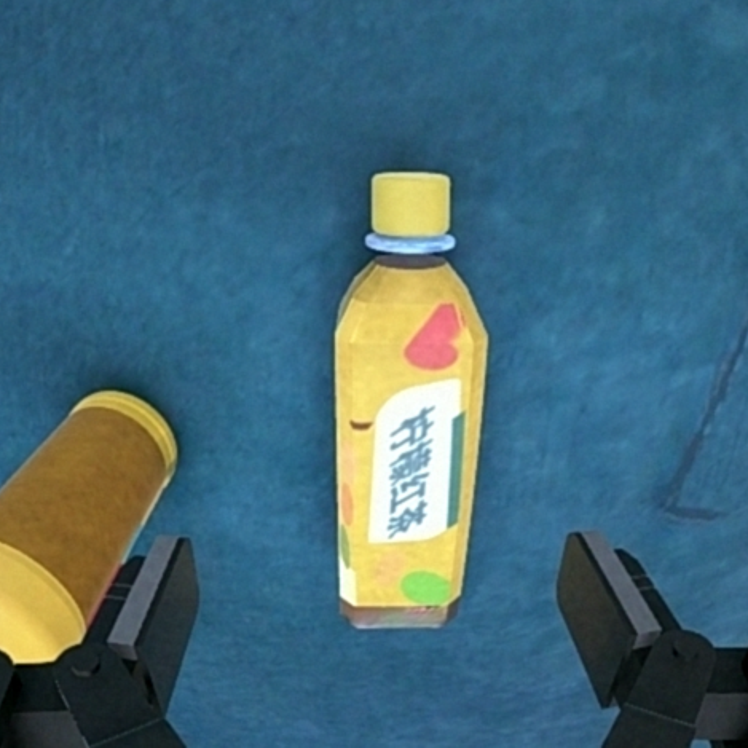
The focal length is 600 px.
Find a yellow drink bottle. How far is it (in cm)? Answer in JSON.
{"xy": [418, 563], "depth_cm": 23.5}
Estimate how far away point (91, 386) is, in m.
0.279
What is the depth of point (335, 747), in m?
0.357
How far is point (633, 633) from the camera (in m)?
0.085
